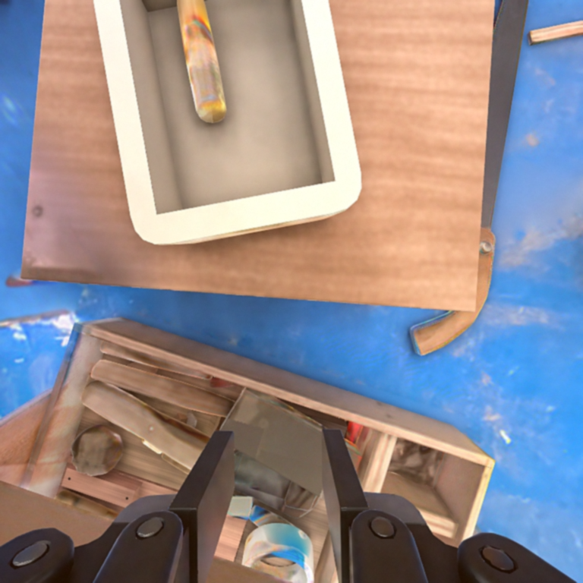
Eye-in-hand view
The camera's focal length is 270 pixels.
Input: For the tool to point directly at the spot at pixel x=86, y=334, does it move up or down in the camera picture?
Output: Up
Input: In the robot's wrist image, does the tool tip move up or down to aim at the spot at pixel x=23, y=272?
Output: Up
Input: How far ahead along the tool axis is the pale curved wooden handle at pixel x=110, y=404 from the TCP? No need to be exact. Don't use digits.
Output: Twenty centimetres
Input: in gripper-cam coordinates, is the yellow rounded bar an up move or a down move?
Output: Up
